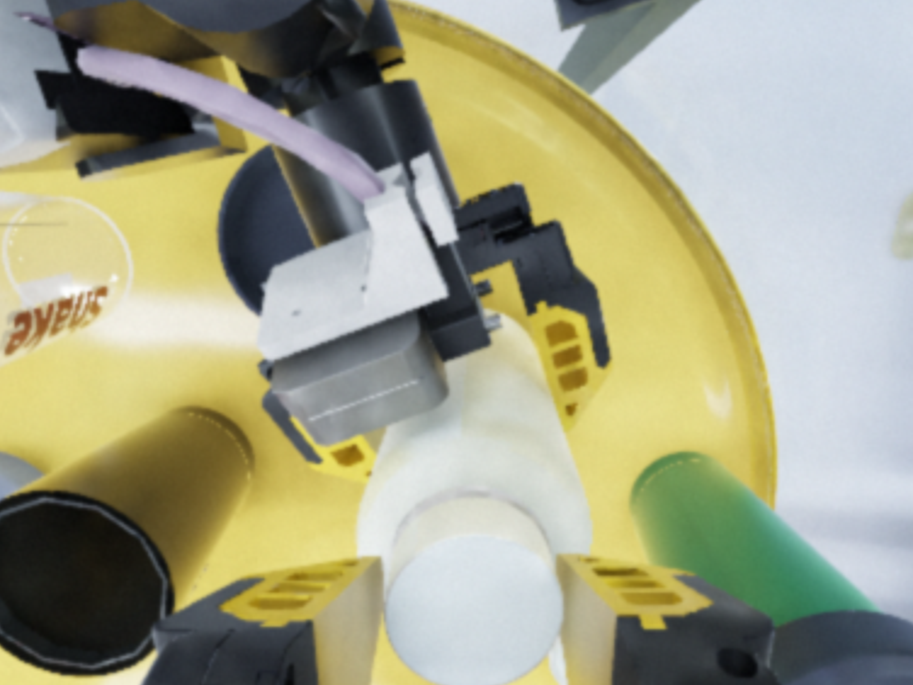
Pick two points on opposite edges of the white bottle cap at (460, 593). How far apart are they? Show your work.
True size ≈ 4.2 cm
Opposite edges: (386, 593), (563, 593)
Size in pixels = 563 − 386 = 177 px
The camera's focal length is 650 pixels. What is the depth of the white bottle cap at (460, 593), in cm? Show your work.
Distance from the camera = focal length × true size ÷ size in pixels = 650 × 4.2 ÷ 177 = 15.4 cm
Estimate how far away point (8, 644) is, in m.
0.28
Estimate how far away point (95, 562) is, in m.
0.34
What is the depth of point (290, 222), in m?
0.32
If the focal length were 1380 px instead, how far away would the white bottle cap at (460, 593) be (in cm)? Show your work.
Distance from the camera = focal length × true size ÷ size in pixels = 1380 × 4.2 ÷ 177 = 32.7 cm
